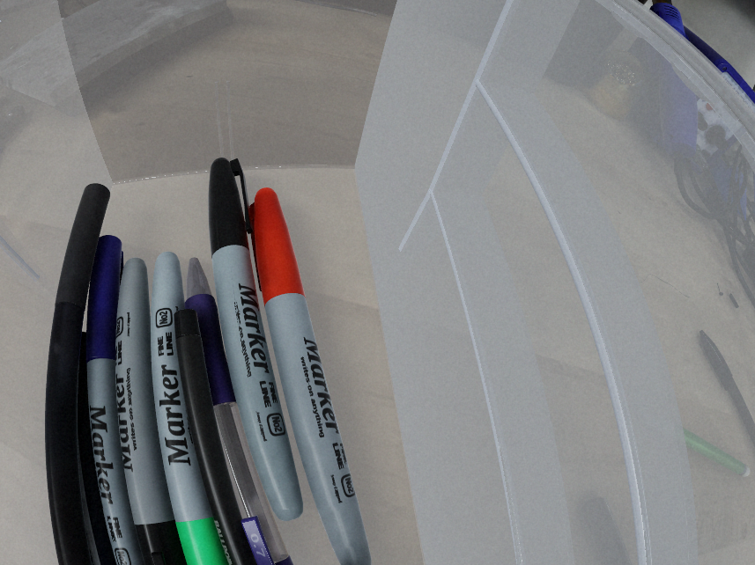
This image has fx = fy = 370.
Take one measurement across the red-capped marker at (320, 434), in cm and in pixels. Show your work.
True size ~ 1.3 cm
Edges: (296, 441), (339, 430)
Apparent size = sqrt((339 - 296)**2 + (441 - 430)**2) = 44 px
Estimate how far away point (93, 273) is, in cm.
9.7
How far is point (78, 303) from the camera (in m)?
0.087
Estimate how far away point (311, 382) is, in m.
0.102
